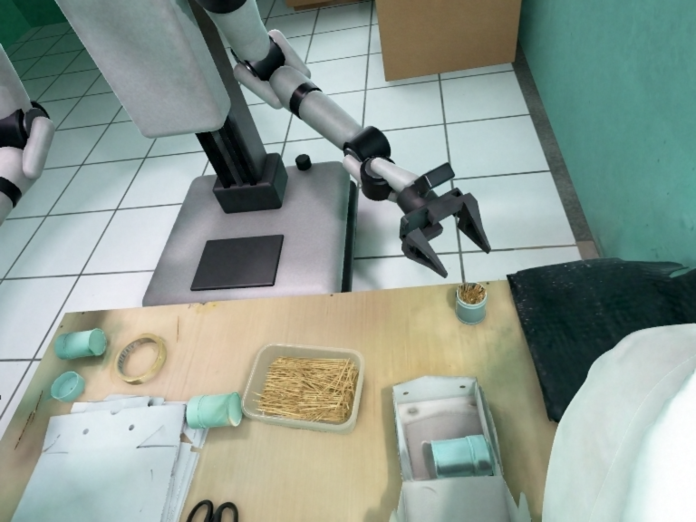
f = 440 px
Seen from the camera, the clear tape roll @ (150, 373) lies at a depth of 29.3 inches.
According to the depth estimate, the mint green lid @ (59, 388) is 30.4 inches from the camera.
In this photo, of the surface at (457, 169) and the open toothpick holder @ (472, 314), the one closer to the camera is the open toothpick holder @ (472, 314).
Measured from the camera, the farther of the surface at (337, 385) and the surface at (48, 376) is the surface at (48, 376).
